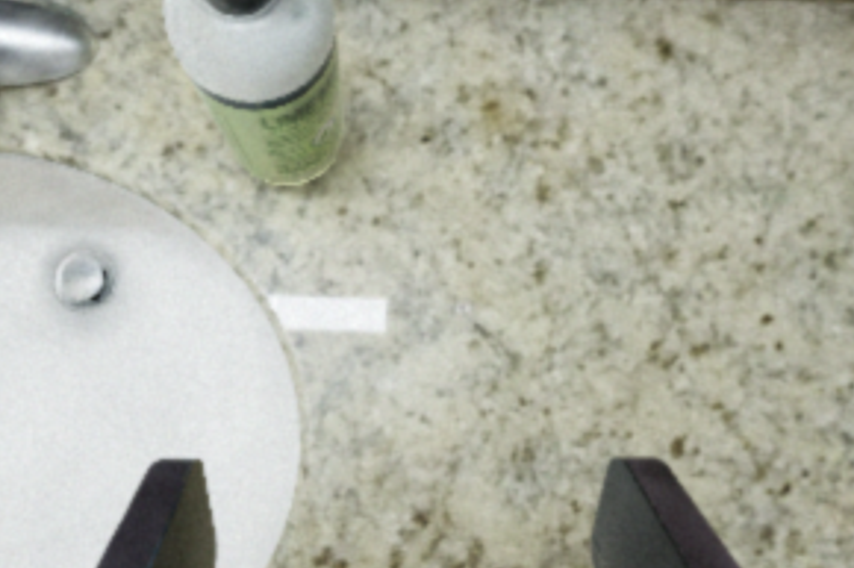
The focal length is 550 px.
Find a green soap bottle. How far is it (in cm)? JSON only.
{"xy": [301, 128], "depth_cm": 25.1}
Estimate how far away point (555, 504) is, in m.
0.32
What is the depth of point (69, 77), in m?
0.33
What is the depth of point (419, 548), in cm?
31.6
